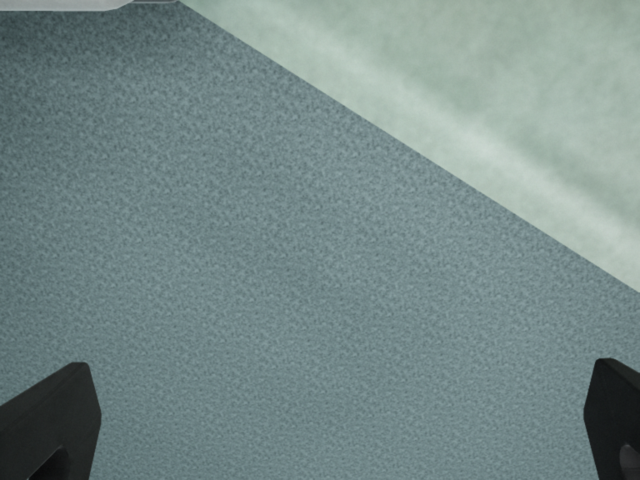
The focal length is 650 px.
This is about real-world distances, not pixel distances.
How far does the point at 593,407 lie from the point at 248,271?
1.830ft

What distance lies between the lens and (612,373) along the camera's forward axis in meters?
0.11

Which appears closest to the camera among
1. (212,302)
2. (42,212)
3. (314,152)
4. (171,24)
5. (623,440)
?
(623,440)

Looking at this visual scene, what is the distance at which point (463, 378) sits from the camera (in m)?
0.72

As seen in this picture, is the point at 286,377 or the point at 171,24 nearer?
the point at 171,24

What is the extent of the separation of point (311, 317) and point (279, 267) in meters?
0.07

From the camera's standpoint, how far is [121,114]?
0.58m

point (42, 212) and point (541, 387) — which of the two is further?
point (541, 387)

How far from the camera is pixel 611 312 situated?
0.67 m

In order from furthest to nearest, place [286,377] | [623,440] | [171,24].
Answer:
[286,377]
[171,24]
[623,440]

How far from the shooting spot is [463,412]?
0.74 metres

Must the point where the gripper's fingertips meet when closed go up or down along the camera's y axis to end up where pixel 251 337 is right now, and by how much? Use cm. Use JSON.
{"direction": "down", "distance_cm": 7.7}

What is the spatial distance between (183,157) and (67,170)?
113 mm

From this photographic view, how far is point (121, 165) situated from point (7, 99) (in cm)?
11.1

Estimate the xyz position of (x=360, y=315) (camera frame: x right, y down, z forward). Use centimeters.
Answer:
(4.2, 7.8, 68.0)

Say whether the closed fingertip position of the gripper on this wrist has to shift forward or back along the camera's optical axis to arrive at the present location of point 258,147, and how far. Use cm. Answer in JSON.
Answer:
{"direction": "forward", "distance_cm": 47.5}

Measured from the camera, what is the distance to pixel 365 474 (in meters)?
0.80

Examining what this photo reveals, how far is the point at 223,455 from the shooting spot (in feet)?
2.59

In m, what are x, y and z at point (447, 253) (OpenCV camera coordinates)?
(0.125, 0.013, 0.640)

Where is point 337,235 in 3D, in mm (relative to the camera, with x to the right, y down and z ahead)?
(17, -4, 635)

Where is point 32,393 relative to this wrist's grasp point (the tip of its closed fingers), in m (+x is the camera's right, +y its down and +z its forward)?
(-0.048, -0.003, -0.018)

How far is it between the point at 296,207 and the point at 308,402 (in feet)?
0.81

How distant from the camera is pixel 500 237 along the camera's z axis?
629 mm

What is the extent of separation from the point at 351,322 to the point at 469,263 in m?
0.14

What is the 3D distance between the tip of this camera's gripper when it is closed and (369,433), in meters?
0.68

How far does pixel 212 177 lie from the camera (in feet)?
2.00

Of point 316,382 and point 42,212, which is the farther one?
point 316,382
